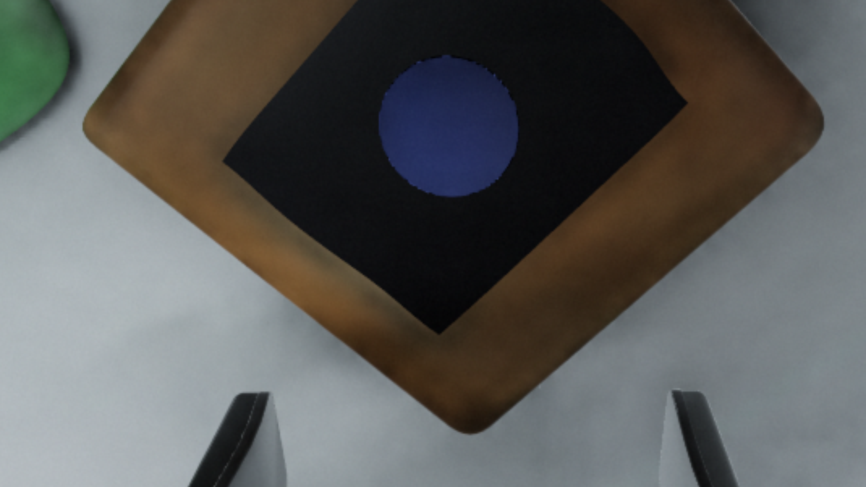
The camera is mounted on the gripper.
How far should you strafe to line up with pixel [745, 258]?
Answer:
Maybe 5.8 cm to the right.
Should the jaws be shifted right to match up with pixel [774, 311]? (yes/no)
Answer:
yes
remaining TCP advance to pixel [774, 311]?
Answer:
Close to 3.9 cm.
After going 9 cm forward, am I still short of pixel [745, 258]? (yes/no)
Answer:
no
